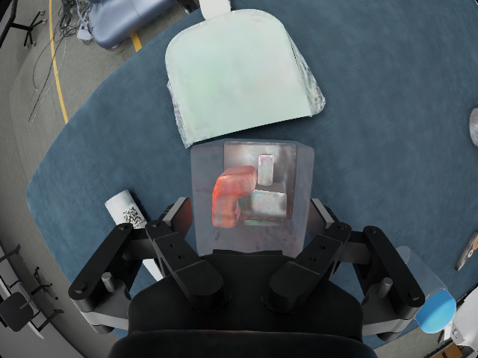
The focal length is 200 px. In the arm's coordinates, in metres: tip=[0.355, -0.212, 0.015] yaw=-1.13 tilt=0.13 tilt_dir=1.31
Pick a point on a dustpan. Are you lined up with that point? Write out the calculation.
Dustpan: at (243, 88)
Going straight down, the gripper lands at: (252, 194)
Error right in the image ≈ -0.011 m
Error up in the image ≈ 0.098 m
Image right, in the arm's axes = (cos(yaw), sin(yaw)) = (cos(-1.13), sin(-1.13)) = (0.427, -0.904)
Image up, in the arm's axes = (-sin(yaw), cos(yaw)) = (0.904, 0.427)
Move = error right * image right + error up * image up = -0.011 * (0.427, -0.904) + 0.098 * (0.904, 0.427) = (0.084, 0.052) m
Goal = tip + move = (0.355, -0.212) + (0.084, 0.052) = (0.439, -0.160) m
Distance to move = sqrt(0.084^2 + 0.052^2) = 0.099 m
Lined up (within 0.02 m)? 0.099 >= 0.02, so no
